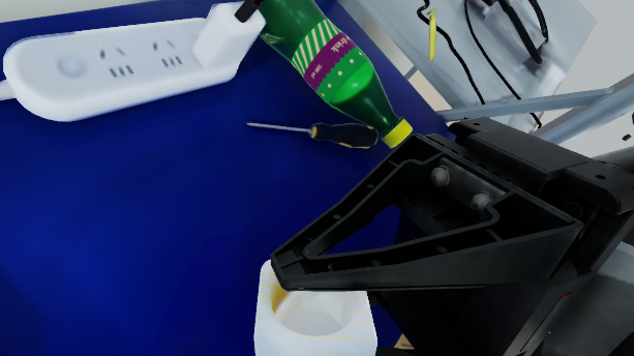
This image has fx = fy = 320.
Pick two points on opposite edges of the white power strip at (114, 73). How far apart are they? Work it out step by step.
Actual span ≈ 6.4 cm
Endpoints: (109, 28), (118, 110)
Span in pixels = √((118 - 109)² + (110 - 28)²) = 82 px
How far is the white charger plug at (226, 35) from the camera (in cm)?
26.0
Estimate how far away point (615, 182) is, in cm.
9.0
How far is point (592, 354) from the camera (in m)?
0.12
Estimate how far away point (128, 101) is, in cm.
25.4
